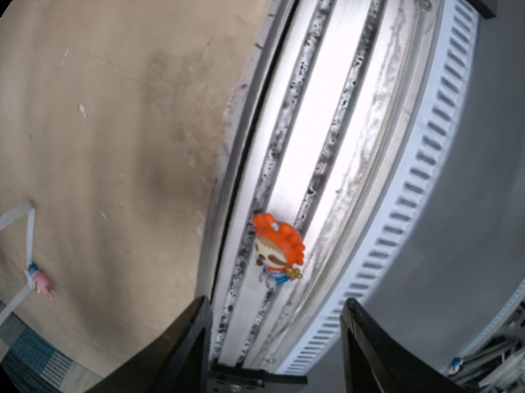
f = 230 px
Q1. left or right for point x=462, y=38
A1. right

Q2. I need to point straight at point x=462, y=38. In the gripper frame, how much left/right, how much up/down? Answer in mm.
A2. right: 130, then up: 146

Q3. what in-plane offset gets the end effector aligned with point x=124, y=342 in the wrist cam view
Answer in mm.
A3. left: 204, then down: 175

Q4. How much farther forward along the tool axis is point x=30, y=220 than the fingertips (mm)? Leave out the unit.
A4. 46

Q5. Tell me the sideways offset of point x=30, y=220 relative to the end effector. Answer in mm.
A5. left: 264

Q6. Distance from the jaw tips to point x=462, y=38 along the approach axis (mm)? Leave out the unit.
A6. 73

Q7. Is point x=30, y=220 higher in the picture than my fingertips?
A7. yes

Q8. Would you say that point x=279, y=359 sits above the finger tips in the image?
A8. no

